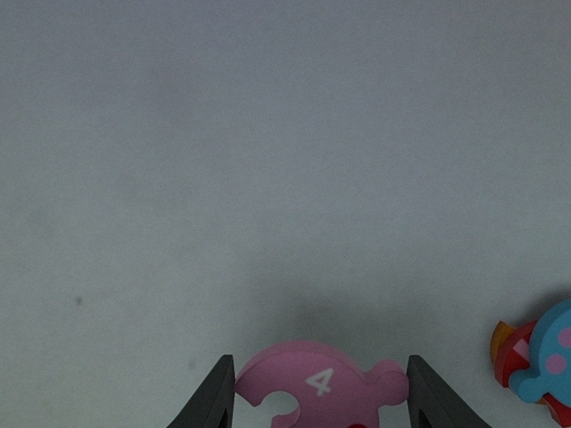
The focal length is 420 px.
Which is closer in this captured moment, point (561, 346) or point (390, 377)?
point (390, 377)

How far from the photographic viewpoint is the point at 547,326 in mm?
176

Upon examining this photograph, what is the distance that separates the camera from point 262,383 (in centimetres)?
13.0

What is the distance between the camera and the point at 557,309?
179 millimetres

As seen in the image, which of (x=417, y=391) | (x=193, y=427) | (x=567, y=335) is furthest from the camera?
(x=567, y=335)

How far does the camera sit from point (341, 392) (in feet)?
0.42

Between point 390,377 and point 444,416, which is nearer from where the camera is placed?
point 444,416

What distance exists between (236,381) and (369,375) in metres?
0.04

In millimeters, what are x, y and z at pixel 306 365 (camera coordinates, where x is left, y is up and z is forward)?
(-7, -47, 129)

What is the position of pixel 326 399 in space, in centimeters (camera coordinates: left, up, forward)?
(-1.3, -5.8, 13.0)

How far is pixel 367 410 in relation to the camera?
0.425 ft

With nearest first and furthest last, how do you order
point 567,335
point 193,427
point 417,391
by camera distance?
1. point 193,427
2. point 417,391
3. point 567,335

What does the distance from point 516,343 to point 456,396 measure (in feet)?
0.34

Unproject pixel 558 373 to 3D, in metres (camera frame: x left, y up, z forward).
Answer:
(-0.118, -0.069, 0.177)

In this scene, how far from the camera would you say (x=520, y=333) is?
0.616 ft

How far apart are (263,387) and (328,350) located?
0.02 meters

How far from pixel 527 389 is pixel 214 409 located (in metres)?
0.15

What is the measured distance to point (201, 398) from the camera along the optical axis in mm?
105

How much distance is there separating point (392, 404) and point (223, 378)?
54 mm

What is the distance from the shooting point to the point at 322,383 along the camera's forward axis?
0.13 metres

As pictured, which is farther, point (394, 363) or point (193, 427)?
point (394, 363)

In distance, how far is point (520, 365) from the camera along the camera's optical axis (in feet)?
0.61

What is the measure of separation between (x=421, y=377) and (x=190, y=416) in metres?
0.06
